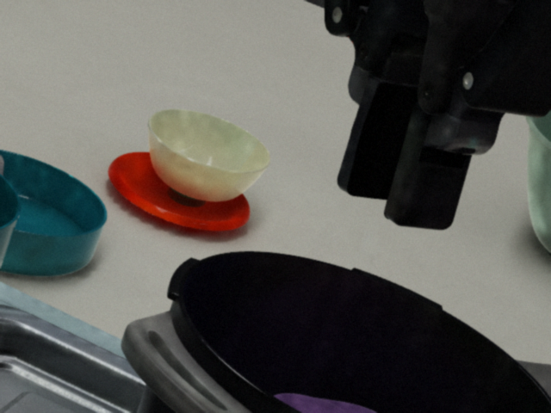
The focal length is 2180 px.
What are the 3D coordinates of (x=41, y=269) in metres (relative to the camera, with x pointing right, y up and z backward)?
(-0.131, -0.035, -1.220)

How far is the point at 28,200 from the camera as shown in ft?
4.299

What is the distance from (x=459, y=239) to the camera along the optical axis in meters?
1.492

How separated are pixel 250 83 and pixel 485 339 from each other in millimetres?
1012

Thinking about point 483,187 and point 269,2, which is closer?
point 483,187

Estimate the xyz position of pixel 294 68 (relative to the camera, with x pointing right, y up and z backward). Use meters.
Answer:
(0.015, 0.108, -1.709)

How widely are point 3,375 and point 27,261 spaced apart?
515mm

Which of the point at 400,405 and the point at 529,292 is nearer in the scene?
the point at 400,405

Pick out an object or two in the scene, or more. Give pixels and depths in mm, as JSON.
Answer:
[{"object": "pale dish", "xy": [176, 141], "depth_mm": 1411}]

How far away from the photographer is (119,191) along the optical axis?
4.432 ft

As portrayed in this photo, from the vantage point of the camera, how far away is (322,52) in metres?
1.770

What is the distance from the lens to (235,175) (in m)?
1.352

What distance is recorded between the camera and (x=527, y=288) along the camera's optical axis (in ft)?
4.762

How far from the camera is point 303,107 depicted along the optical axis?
163.3 cm

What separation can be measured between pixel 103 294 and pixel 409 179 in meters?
0.609

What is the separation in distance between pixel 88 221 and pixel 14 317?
575 millimetres

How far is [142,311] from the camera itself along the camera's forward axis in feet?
4.038

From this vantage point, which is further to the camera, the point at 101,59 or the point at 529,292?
the point at 101,59
